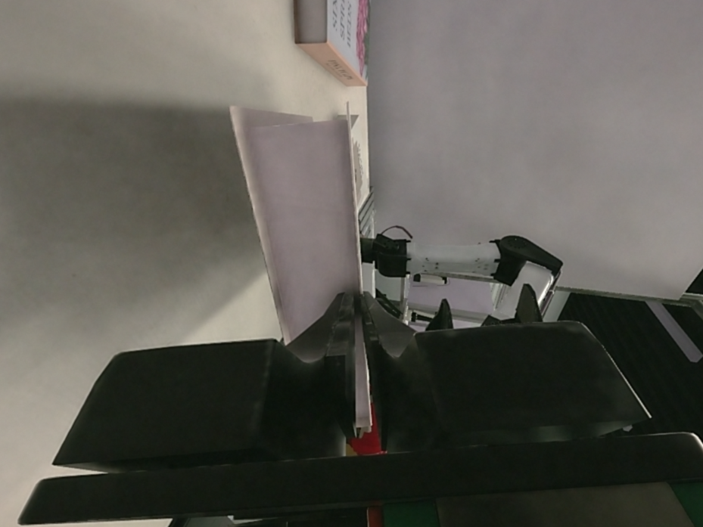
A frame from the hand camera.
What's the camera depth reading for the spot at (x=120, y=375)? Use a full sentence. Along the camera's viewing axis, the spot at (x=120, y=375) is 33 millimetres out.
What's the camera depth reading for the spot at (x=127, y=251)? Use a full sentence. Along the camera's viewing axis, the spot at (x=127, y=251) is 200 millimetres out.
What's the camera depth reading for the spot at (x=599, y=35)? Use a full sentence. Along the camera's viewing axis, the spot at (x=599, y=35) is 612 millimetres out.
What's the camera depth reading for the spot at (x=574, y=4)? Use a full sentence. Along the camera's viewing axis, the spot at (x=574, y=4) is 597 millimetres out.
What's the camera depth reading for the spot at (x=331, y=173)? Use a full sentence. Along the camera's viewing axis, the spot at (x=331, y=173) is 119 millimetres out.
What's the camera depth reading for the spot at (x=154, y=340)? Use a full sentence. Along the camera's viewing axis, the spot at (x=154, y=340) is 228 millimetres out.
